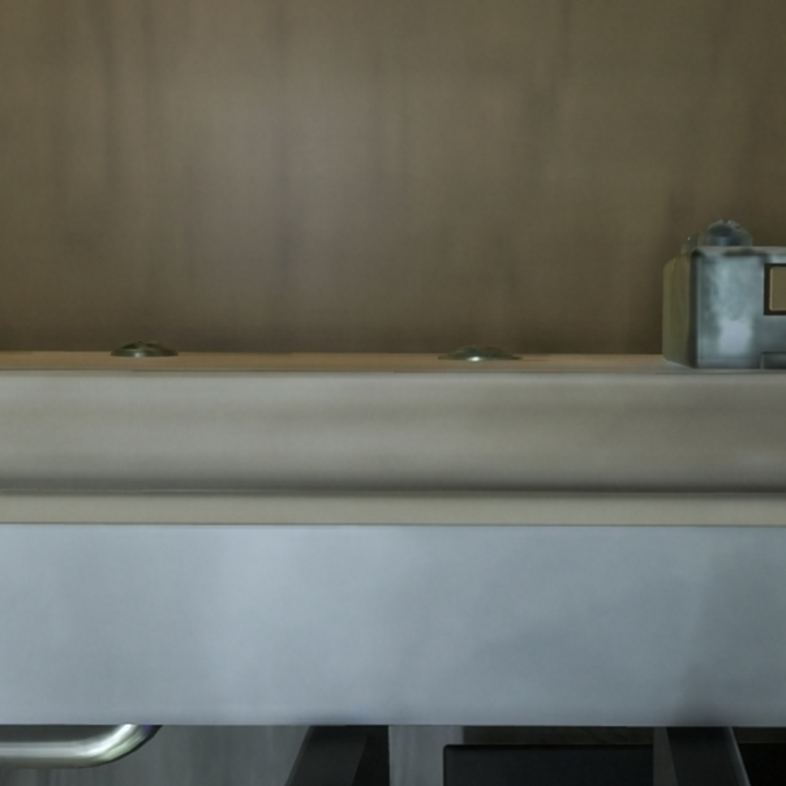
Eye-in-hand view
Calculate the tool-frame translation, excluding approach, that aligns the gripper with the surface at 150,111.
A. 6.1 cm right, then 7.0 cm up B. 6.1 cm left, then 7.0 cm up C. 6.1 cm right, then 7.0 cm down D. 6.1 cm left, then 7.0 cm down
B

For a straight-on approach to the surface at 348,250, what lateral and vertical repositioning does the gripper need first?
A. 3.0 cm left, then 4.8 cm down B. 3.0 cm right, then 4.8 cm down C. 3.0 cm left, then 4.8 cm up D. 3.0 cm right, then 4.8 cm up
C

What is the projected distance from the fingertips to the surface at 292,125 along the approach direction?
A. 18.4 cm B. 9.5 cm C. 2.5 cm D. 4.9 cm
B

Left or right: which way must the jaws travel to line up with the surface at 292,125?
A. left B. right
A

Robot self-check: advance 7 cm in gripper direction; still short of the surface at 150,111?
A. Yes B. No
A

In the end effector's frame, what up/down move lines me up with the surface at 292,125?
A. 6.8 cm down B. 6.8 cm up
B

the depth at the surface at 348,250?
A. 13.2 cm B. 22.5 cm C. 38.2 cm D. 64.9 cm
B

